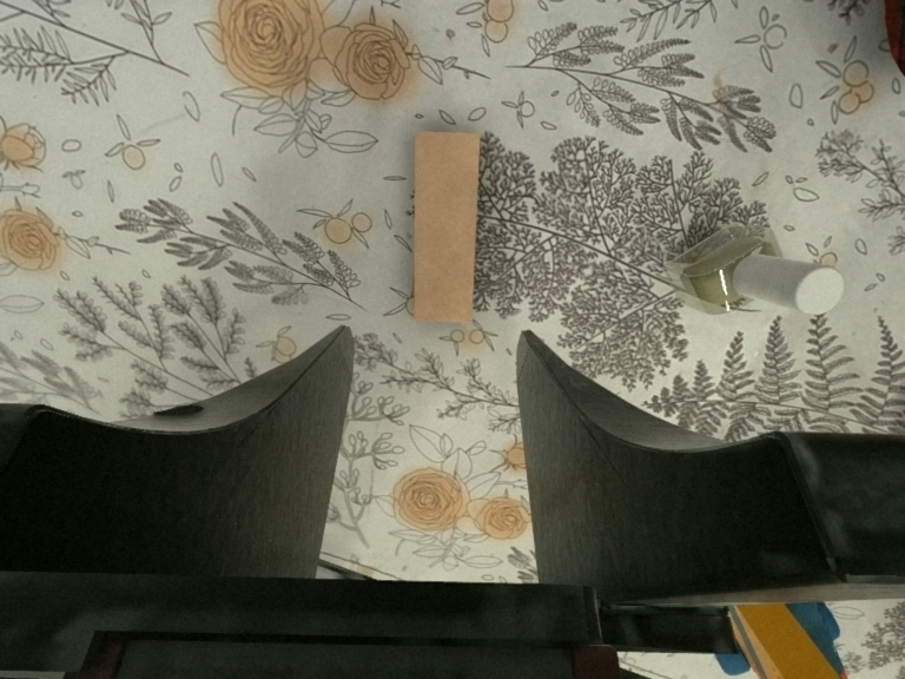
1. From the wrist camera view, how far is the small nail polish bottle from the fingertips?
The gap is 11cm.
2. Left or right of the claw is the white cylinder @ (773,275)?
The answer is right.
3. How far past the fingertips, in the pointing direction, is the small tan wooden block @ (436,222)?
5cm in the pointing direction.
